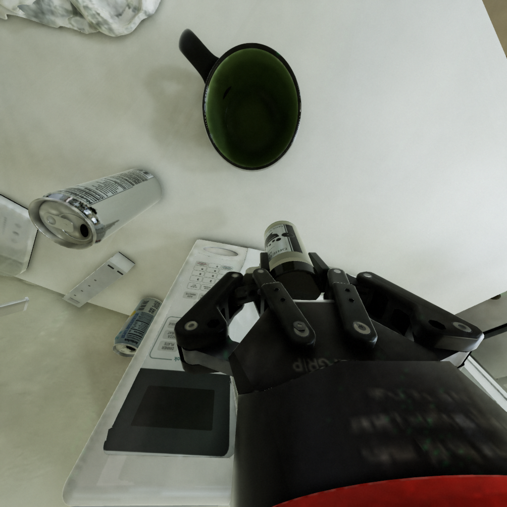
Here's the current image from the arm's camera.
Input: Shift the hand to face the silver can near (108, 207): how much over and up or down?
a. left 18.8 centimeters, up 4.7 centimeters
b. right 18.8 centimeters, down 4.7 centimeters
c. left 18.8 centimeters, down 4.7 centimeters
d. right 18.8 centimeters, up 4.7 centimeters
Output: a
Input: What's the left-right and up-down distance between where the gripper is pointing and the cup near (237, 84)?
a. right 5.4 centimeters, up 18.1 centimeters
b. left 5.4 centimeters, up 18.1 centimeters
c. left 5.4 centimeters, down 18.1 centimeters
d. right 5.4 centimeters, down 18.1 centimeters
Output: b
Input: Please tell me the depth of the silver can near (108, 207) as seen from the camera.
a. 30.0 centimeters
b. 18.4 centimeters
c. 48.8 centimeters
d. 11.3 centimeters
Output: b
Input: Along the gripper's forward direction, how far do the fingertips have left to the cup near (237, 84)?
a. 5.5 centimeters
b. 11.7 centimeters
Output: b
